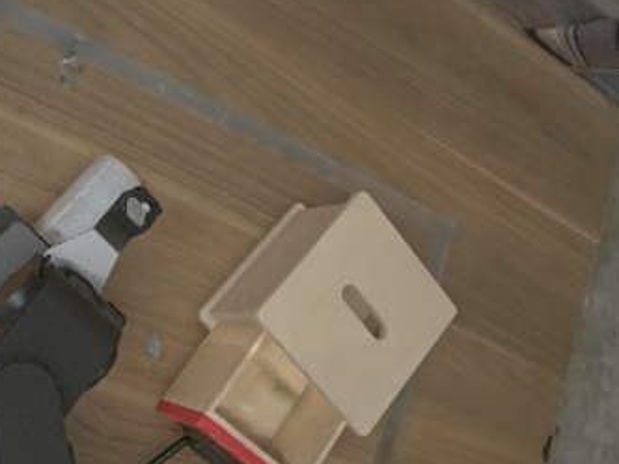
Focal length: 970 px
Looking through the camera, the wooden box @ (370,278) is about 82 cm away.
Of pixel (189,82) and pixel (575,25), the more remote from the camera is pixel (575,25).
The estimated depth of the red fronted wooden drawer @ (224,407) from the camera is 85 cm.
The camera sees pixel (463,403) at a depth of 102 cm.
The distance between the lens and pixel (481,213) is 105 cm.
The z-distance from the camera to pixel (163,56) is 85 cm.
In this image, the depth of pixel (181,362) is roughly 84 cm.
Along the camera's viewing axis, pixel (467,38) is 105 cm out.
